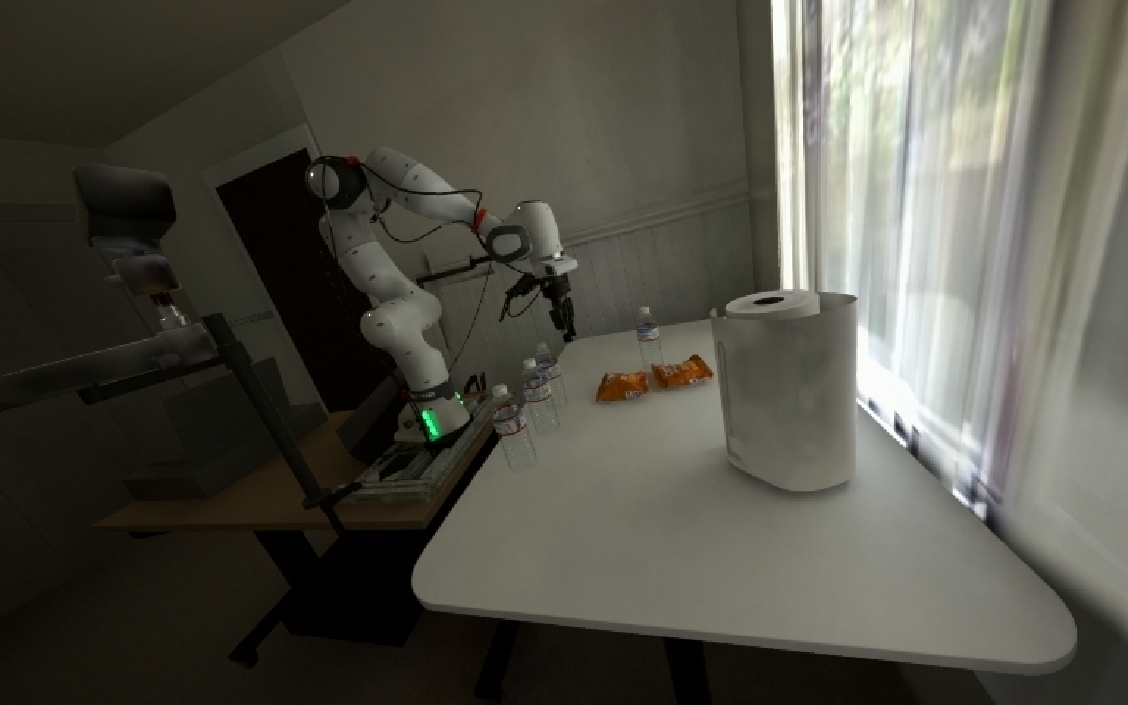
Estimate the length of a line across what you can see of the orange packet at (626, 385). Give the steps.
True span ≈ 13.9 cm
Opposite edges: (598, 388), (647, 384)
Span in pixels = √((647 − 598)² + (388 − 384)²) = 49 px
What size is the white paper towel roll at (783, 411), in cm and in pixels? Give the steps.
True span ≈ 30.5 cm
Opposite edges: (783, 289), (783, 489)
Span in pixels = 489 − 289 = 200 px
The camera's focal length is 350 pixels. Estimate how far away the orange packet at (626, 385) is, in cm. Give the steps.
Distance = focal length × true span ÷ span in pixels = 350 × 13.9 ÷ 49 = 99.3 cm
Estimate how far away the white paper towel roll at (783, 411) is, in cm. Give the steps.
Distance = focal length × true span ÷ span in pixels = 350 × 30.5 ÷ 200 = 53.4 cm
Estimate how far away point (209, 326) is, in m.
0.682
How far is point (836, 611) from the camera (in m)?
0.381
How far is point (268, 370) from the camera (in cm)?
130.2
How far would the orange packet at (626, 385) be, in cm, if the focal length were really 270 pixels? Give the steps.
Distance = focal length × true span ÷ span in pixels = 270 × 13.9 ÷ 49 = 76.6 cm
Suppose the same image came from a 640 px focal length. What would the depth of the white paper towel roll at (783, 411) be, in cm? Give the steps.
Distance = focal length × true span ÷ span in pixels = 640 × 30.5 ÷ 200 = 97.6 cm
